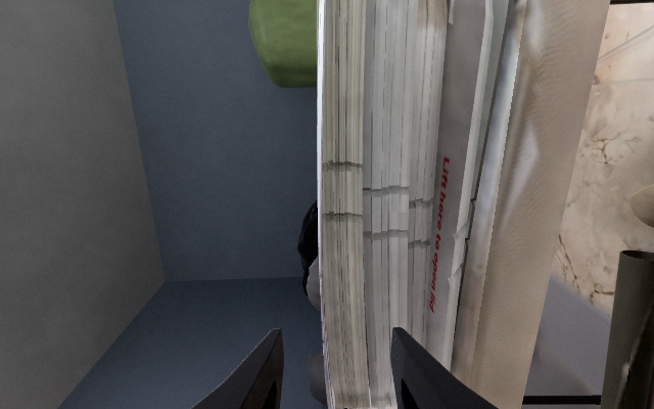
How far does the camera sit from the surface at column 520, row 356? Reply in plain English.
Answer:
The camera depth at the surface at column 520, row 356 is 23.1 centimetres.
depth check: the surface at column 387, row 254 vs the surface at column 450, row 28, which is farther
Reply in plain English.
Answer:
Seen from the camera, of the surface at column 387, row 254 and the surface at column 450, row 28 the further one is the surface at column 387, row 254.
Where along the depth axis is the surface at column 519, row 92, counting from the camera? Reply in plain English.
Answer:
The range from the camera to the surface at column 519, row 92 is 17.7 centimetres.
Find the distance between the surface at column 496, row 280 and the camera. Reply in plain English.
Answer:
The distance from the camera to the surface at column 496, row 280 comes out to 21.2 centimetres.
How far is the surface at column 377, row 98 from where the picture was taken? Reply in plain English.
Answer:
The picture puts the surface at column 377, row 98 at a depth of 20.7 centimetres.
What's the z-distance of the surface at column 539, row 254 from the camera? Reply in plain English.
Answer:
The estimated depth of the surface at column 539, row 254 from the camera is 20.6 centimetres.
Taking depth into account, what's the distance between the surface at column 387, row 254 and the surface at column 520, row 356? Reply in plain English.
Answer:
As the crow flies, the surface at column 387, row 254 to the surface at column 520, row 356 is 12.0 centimetres.
